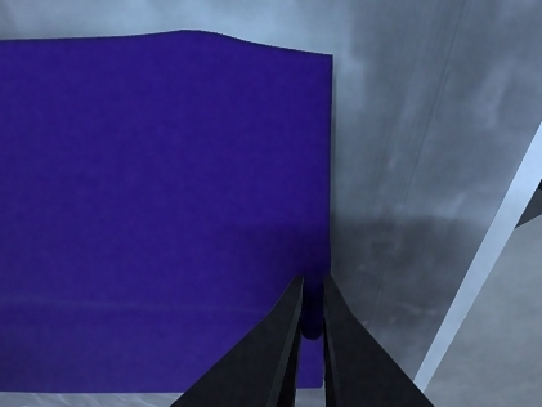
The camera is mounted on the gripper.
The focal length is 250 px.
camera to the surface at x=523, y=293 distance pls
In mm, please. 910
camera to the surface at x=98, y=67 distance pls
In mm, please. 89
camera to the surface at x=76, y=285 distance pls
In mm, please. 140
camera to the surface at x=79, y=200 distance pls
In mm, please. 115
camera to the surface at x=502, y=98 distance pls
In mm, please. 67
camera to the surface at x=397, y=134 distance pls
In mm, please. 80
